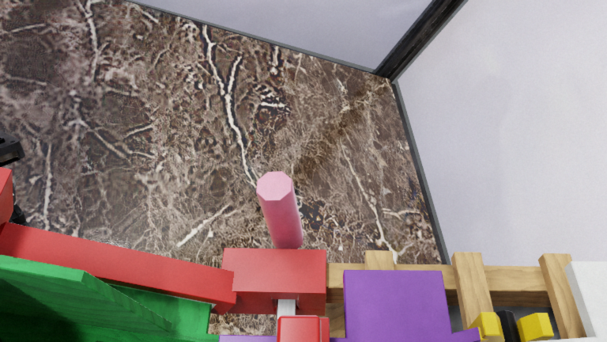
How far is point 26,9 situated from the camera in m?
0.59

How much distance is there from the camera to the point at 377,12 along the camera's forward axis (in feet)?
2.64

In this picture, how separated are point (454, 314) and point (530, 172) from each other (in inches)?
19.77

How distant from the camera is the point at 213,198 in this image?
1.872 ft

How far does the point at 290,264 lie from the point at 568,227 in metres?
0.50

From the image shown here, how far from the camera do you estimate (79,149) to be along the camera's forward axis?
0.53 meters

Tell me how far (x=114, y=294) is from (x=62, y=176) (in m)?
0.42

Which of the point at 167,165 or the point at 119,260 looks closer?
the point at 119,260

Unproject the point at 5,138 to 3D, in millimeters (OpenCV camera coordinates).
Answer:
(-234, -25, 374)

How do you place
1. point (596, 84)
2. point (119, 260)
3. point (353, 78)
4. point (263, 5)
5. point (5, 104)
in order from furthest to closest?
1. point (353, 78)
2. point (263, 5)
3. point (596, 84)
4. point (5, 104)
5. point (119, 260)

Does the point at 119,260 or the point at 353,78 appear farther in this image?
the point at 353,78

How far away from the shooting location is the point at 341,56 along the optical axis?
881 mm

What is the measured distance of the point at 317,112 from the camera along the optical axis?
29.09 inches

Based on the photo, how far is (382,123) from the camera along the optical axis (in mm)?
797

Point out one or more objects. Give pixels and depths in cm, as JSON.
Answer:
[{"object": "pink peg", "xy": [281, 187], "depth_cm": 16.1}]

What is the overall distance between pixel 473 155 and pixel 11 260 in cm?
68.5

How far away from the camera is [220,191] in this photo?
1.902ft

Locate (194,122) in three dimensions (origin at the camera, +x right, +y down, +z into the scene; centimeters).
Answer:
(-14.2, -6.3, 61.8)
